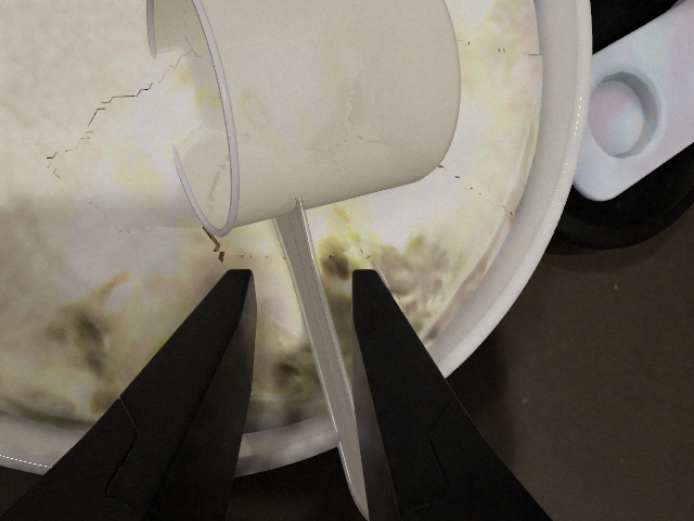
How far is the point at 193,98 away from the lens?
0.462ft

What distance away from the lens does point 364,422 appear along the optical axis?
0.098 metres

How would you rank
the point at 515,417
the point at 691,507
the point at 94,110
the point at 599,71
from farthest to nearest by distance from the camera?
1. the point at 691,507
2. the point at 515,417
3. the point at 599,71
4. the point at 94,110

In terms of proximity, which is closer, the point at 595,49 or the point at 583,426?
the point at 595,49

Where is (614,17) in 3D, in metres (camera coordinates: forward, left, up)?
(0.187, -0.073, 0.067)

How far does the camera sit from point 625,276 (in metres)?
0.233

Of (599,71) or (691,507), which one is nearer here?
(599,71)

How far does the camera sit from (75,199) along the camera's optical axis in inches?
4.99

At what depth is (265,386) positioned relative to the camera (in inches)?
5.21

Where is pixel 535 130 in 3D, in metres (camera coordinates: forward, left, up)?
(0.153, -0.042, 0.029)

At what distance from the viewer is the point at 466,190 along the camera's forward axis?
14.4 cm

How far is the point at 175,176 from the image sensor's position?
5.47 inches

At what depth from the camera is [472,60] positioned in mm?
149

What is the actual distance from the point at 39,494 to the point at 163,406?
0.017 meters

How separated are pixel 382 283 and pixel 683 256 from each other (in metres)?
0.174

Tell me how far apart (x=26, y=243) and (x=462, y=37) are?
9.8cm

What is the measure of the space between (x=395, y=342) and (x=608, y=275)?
157mm
